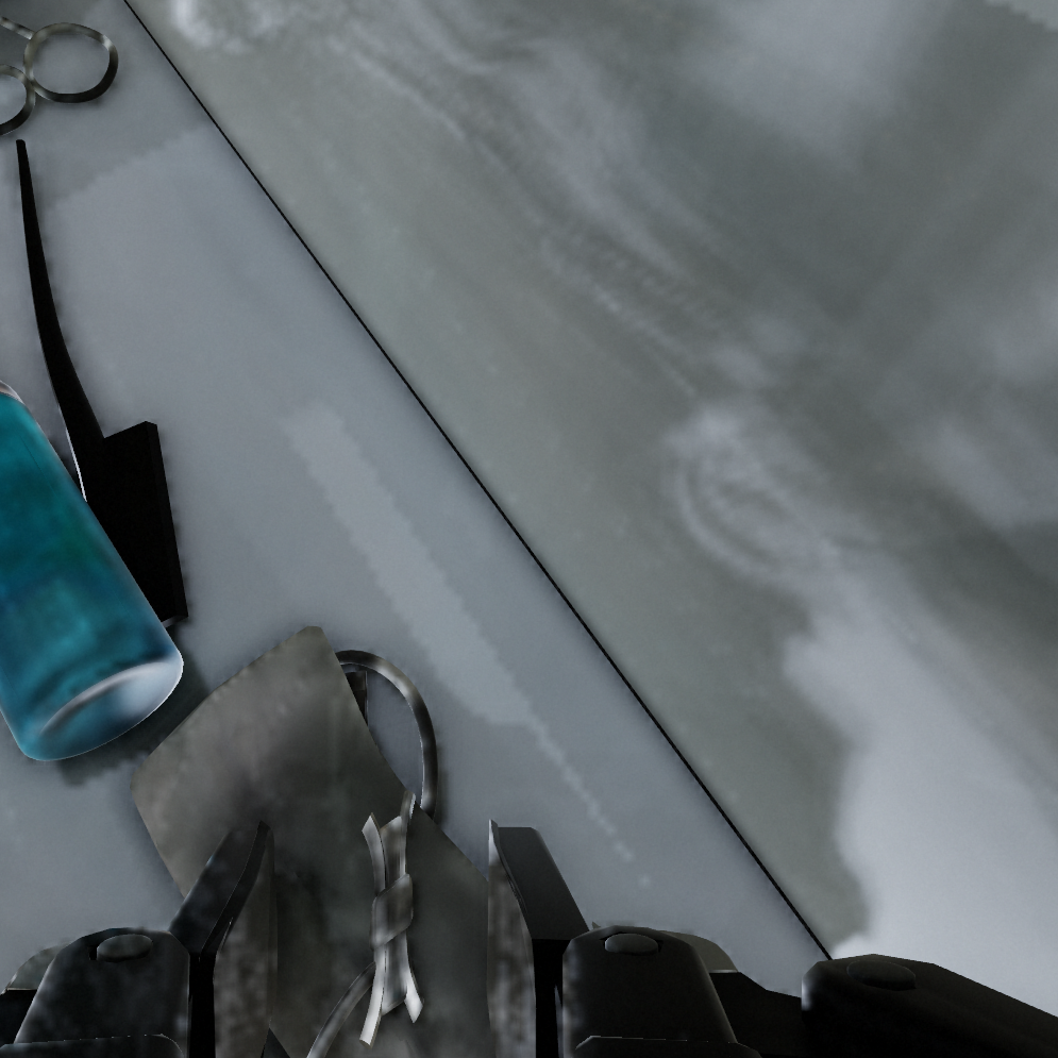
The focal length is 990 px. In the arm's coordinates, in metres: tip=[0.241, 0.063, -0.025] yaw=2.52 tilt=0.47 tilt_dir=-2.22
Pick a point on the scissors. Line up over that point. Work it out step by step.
Scissors: pixel (5, 128)
Going straight down, the gripper lands at: (379, 920)
Gap right in the picture ~ -0.088 m
Gap up in the picture ~ 0.173 m
Picture right, in the arm's axes = (cos(yaw), sin(yaw)) = (cos(2.52), sin(2.52)) = (-0.813, 0.582)
Picture up, in the arm's axes = (-sin(yaw), cos(yaw)) = (-0.582, -0.813)
Move = gap right * picture right + gap up * picture up = -0.088 * (-0.813, 0.582) + 0.173 * (-0.582, -0.813) = (-0.029, -0.192) m
New position = tip + move = (0.241, 0.063) + (-0.029, -0.192) = (0.212, -0.129) m
Length of the move = sqrt((-0.029)**2 + (-0.192)**2) = 0.194 m
Lined up to begin with (within 0.02 m)? 0.194 >= 0.02, so no
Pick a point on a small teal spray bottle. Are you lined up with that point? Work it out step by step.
Small teal spray bottle: pixel (30, 628)
Going straight down, the gripper lands at: (379, 920)
Gap right in the picture ~ -0.051 m
Gap up in the picture ~ 0.039 m
Picture right, in the arm's axes = (cos(yaw), sin(yaw)) = (cos(2.52), sin(2.52)) = (-0.813, 0.582)
Picture up, in the arm's axes = (-sin(yaw), cos(yaw)) = (-0.582, -0.813)
Move = gap right * picture right + gap up * picture up = -0.051 * (-0.813, 0.582) + 0.039 * (-0.582, -0.813) = (0.019, -0.061) m
New position = tip + move = (0.241, 0.063) + (0.019, -0.061) = (0.260, 0.002) m
Length of the move = sqrt(0.019**2 + (-0.061)**2) = 0.064 m
Lined up (within 0.02 m)? 0.064 >= 0.02, so no
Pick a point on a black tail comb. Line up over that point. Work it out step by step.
Black tail comb: pixel (133, 483)
Going straight down, the gripper lands at: (379, 920)
Gap right in the picture ~ -0.046 m
Gap up in the picture ~ 0.076 m
Picture right, in the arm's axes = (cos(yaw), sin(yaw)) = (cos(2.52), sin(2.52)) = (-0.813, 0.582)
Picture up, in the arm's axes = (-sin(yaw), cos(yaw)) = (-0.582, -0.813)
Move = gap right * picture right + gap up * picture up = -0.046 * (-0.813, 0.582) + 0.076 * (-0.582, -0.813) = (-0.007, -0.089) m
New position = tip + move = (0.241, 0.063) + (-0.007, -0.089) = (0.234, -0.026) m
Length of the move = sqrt((-0.007)**2 + (-0.089)**2) = 0.089 m
Lined up to begin with (within 0.02 m)? 0.089 >= 0.02, so no
